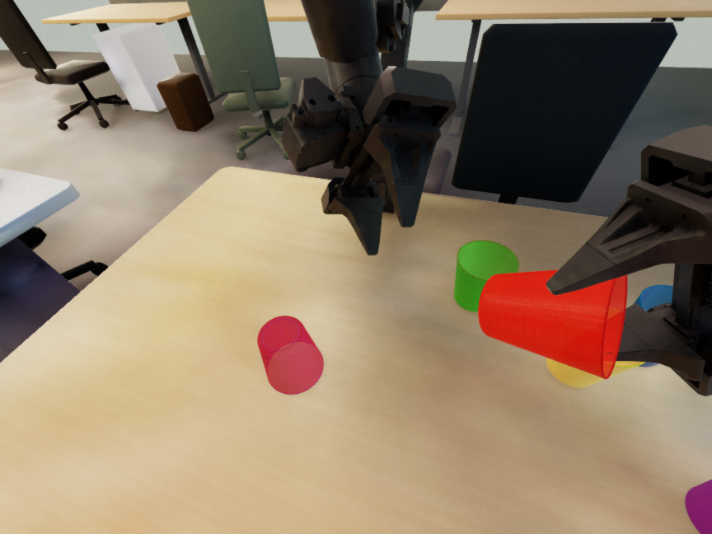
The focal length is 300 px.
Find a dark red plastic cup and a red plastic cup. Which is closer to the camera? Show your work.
Dark red plastic cup: at (287, 367), depth ≈ 34.0 cm
Red plastic cup: at (580, 332), depth ≈ 18.6 cm
Comparison: 18.6 < 34.0
Answer: red plastic cup
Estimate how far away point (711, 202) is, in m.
0.15
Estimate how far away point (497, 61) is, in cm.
81.0
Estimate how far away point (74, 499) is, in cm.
32.2
